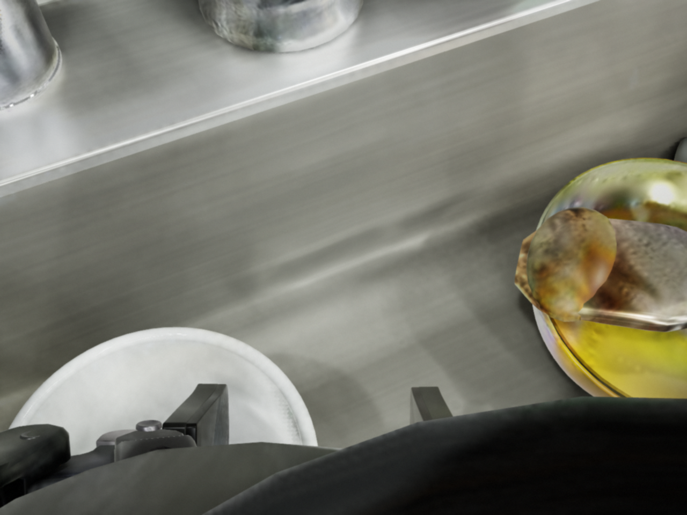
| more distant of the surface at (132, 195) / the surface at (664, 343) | surface at (664, 343) |
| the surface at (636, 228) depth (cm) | 29 |
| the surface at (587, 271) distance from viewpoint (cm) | 28 |
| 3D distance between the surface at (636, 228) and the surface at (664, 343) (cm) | 5 |
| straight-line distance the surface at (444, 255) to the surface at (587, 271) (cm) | 9 |
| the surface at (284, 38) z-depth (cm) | 25 |
